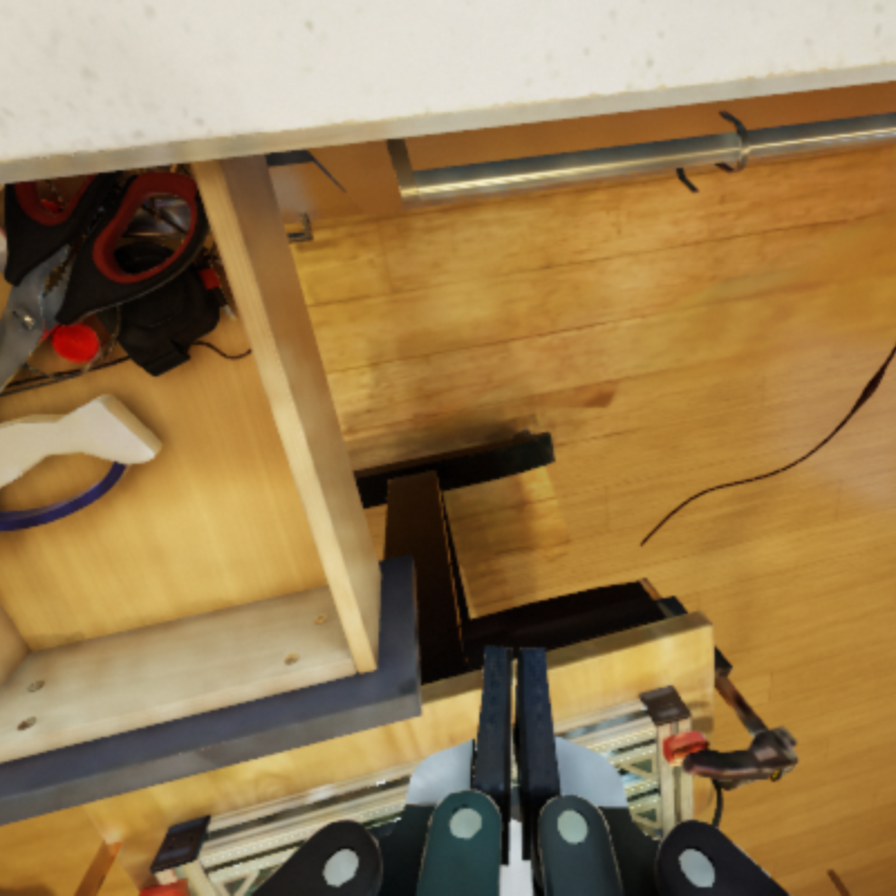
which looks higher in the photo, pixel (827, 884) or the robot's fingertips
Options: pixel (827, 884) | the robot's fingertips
the robot's fingertips
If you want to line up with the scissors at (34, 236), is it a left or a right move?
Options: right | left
left
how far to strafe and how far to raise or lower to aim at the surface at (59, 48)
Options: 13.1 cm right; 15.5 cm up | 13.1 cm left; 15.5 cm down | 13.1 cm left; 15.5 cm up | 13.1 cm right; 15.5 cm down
13.1 cm left; 15.5 cm up
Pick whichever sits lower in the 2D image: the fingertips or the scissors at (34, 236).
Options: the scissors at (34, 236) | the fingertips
the fingertips
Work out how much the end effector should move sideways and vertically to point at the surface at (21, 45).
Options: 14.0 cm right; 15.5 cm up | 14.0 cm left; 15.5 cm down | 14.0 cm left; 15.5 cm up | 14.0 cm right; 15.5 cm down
14.0 cm left; 15.5 cm up
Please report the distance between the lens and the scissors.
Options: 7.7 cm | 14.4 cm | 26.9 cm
26.9 cm
